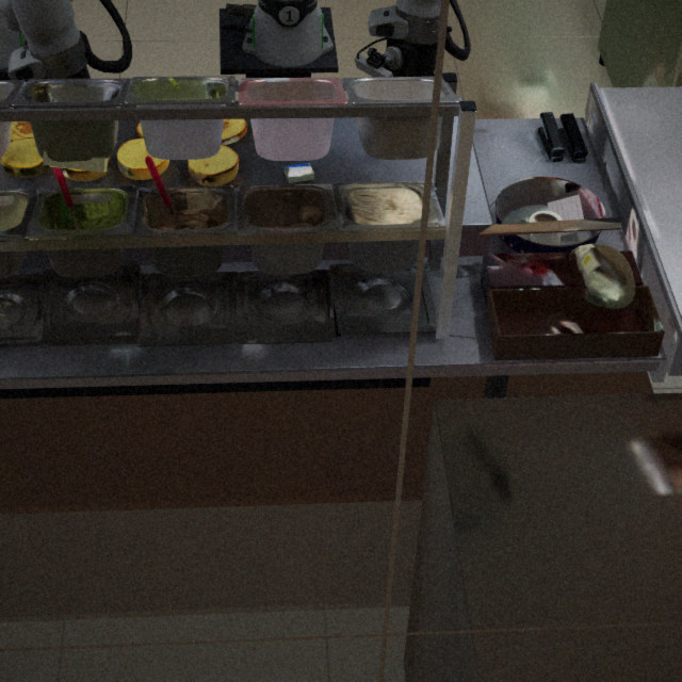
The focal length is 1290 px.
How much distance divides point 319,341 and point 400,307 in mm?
163

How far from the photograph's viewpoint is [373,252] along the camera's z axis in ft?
6.81

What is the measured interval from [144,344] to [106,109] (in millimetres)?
453

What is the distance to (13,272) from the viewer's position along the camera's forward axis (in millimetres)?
2069

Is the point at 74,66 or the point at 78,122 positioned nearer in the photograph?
the point at 78,122

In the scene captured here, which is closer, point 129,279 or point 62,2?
point 62,2

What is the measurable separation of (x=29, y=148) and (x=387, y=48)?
69.1cm

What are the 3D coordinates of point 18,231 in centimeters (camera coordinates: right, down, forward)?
(-50.2, -17.0, 200.4)

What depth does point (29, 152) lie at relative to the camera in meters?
2.35

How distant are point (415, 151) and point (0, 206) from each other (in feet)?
2.34

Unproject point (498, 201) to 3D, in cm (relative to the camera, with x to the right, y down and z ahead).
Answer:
(29.0, -25.6, 237.1)

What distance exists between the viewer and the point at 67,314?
219.2cm

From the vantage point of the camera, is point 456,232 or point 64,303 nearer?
point 456,232

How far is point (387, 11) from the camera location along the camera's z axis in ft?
7.09

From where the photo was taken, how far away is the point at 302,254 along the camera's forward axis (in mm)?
2068

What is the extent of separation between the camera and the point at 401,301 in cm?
222.9

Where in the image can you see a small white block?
(302, 171)

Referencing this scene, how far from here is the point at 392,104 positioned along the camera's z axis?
1.88m
